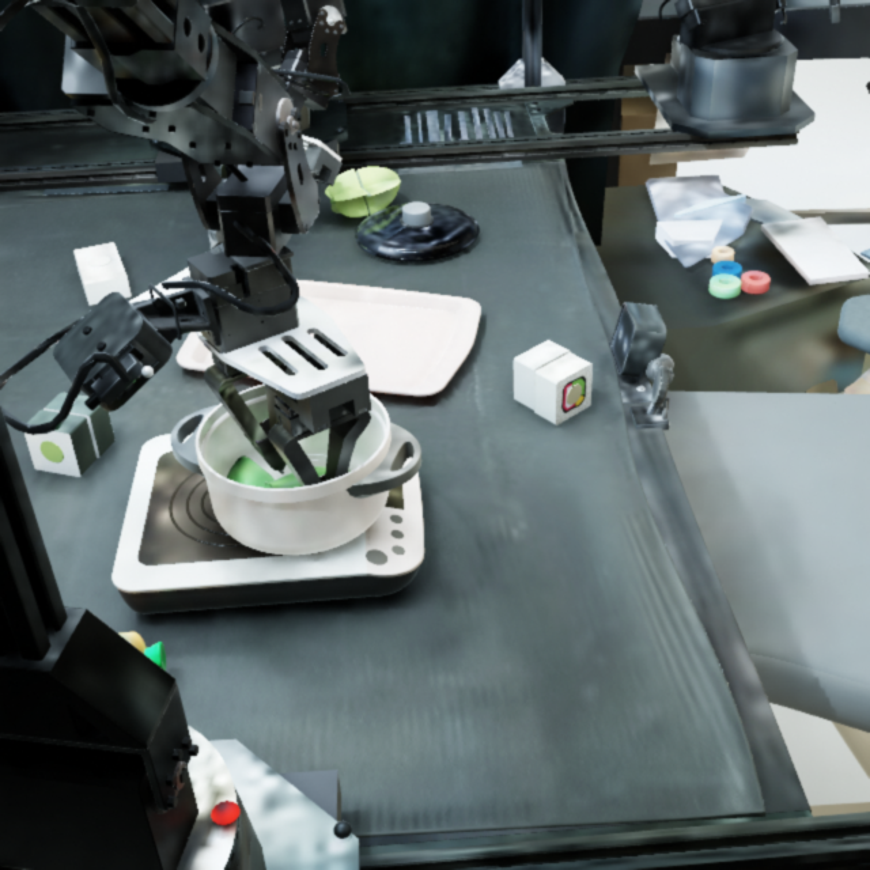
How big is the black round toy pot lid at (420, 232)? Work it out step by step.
Physical span ≈ 11.6 cm
Edge pixels: (355, 232), (479, 232)
Apparent span = 479 - 355 = 124 px
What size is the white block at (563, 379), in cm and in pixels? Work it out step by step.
Physical span ≈ 4.7 cm
Edge pixels: (563, 356), (563, 421)
Apparent span = 421 - 356 = 65 px
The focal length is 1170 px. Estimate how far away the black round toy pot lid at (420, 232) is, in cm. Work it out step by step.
Depth = focal length × physical span / apparent span = 1170 × 11.6 / 124 = 109.5 cm
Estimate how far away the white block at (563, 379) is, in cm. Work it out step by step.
Depth = focal length × physical span / apparent span = 1170 × 4.7 / 65 = 84.6 cm
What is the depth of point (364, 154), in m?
1.220
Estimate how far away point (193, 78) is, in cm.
46.8
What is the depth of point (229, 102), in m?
0.516
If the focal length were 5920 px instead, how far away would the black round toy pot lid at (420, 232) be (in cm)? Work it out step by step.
Depth = focal length × physical span / apparent span = 5920 × 11.6 / 124 = 553.8 cm
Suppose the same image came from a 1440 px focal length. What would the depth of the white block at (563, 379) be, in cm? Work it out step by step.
Depth = focal length × physical span / apparent span = 1440 × 4.7 / 65 = 104.1 cm
